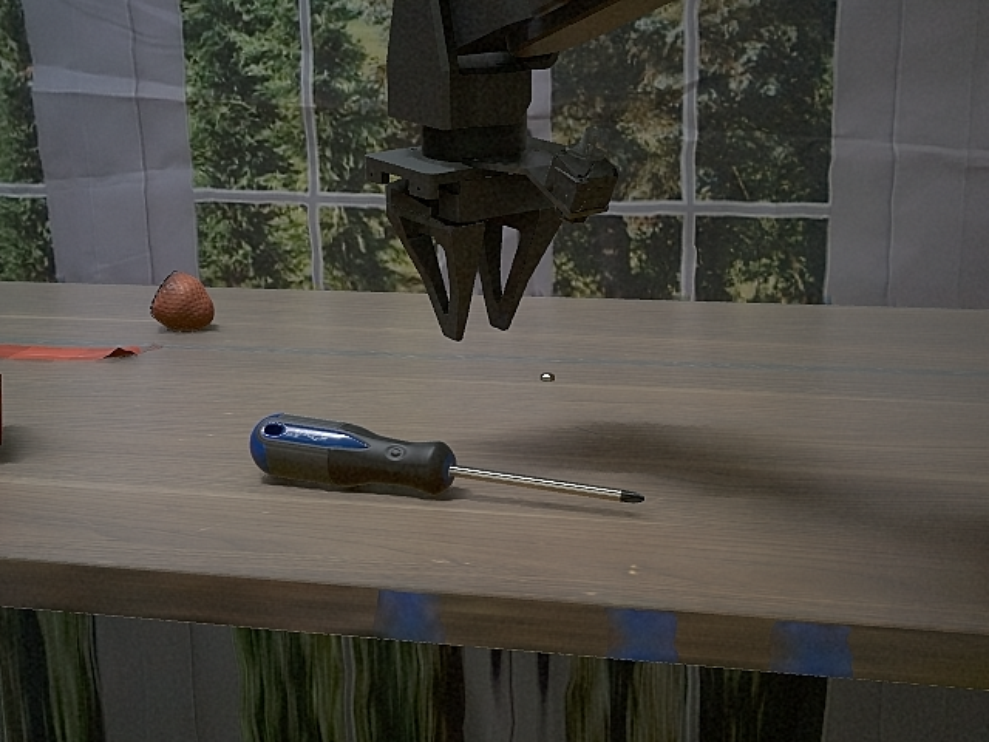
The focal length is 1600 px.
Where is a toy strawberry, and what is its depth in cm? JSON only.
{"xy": [197, 311], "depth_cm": 125.2}
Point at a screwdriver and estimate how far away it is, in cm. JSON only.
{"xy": [438, 462], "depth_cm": 80.0}
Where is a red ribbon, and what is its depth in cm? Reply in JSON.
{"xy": [71, 353], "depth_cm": 118.2}
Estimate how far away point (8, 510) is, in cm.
79.6
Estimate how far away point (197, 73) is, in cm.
143.3
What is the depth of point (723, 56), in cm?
131.9
